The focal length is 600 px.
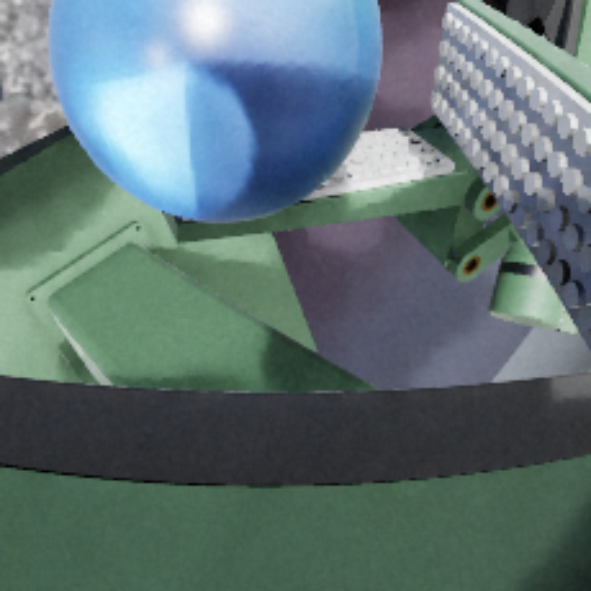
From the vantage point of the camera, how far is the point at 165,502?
22mm

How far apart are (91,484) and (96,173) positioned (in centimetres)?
72.9

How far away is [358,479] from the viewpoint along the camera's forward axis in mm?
25

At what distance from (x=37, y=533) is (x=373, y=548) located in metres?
0.013

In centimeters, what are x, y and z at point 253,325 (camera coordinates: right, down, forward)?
(-3.9, 2.7, 55.2)

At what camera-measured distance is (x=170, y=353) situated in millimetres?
553

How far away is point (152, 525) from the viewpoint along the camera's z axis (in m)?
0.022

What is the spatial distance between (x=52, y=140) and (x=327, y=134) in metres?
0.663

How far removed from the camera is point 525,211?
7.6cm

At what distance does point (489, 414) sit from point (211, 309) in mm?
567

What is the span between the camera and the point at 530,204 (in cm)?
7.7

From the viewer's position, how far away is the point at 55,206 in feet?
2.211

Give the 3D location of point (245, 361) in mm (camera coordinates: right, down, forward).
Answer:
(-42, 57, 518)

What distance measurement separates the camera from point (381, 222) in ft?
5.143

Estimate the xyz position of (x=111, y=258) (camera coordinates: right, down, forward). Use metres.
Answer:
(-0.230, -0.043, 0.725)

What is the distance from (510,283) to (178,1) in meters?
0.475

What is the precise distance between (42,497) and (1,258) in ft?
2.350

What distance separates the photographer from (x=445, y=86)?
0.101 meters
